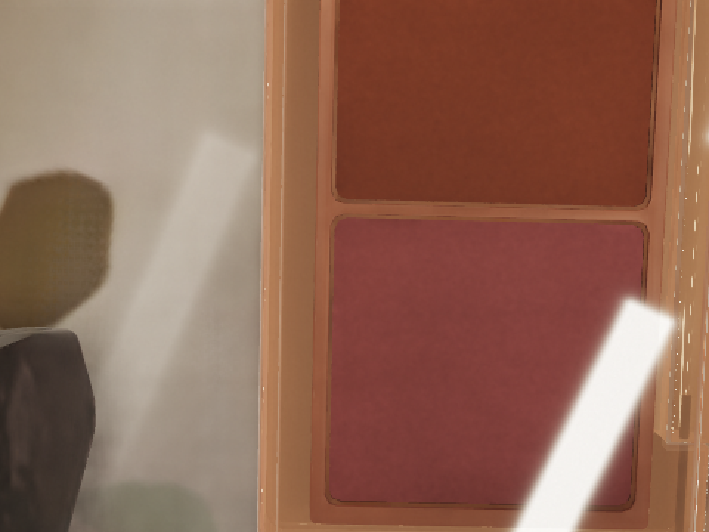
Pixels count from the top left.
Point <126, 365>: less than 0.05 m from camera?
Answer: No
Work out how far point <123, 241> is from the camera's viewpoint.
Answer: Approximately 0.115 m
